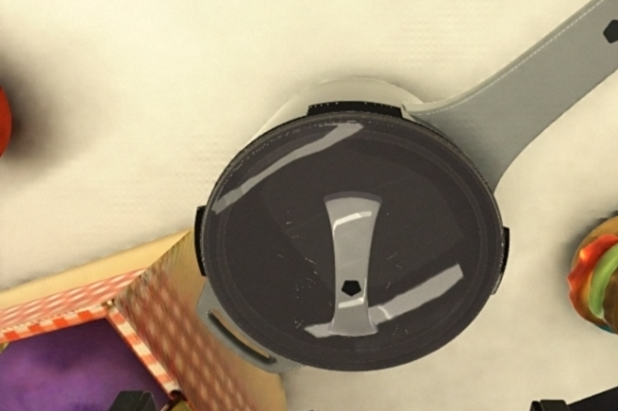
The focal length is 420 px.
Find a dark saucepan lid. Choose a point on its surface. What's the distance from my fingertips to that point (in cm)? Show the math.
Where the fingertips would meet: pixel (343, 387), depth ≈ 10.7 cm
Dark saucepan lid: pixel (381, 244), depth ≈ 14.5 cm
Forward = object depth - fingertip depth = 14.5 - 10.7 = 3.8 cm
Right of the fingertips ≈ 1.1 cm
Down from the fingertips ≈ -3.0 cm
Distance = √(forward² + right² + down²) = √(3.8² + 1.1² + (-3.0)²) = 5.0 cm
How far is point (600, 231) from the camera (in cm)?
23.3
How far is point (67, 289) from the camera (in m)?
0.190
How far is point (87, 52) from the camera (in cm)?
21.1
